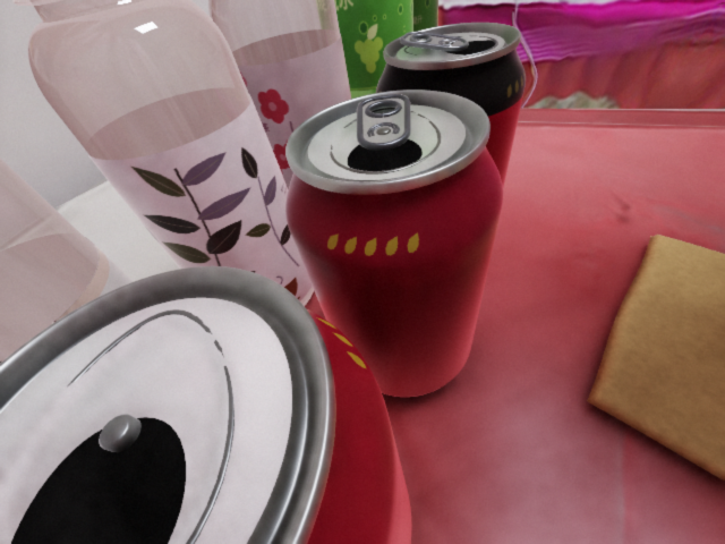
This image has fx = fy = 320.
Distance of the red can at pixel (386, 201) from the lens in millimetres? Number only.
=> 72
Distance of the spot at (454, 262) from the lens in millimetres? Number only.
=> 82
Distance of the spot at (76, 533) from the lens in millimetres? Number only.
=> 64
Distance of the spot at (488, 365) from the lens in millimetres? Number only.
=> 154
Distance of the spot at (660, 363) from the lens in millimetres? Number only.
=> 134
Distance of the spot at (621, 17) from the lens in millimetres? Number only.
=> 758
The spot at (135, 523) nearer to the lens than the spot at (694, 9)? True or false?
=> true
